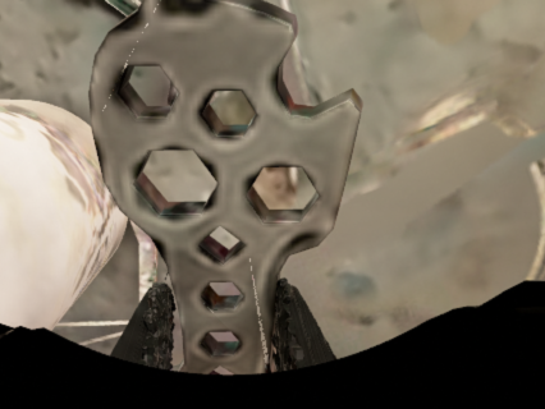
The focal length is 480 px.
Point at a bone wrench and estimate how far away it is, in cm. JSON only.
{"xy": [246, 32], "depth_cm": 8.0}
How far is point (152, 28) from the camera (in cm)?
8.0
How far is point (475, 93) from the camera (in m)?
0.248
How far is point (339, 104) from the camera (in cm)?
8.8
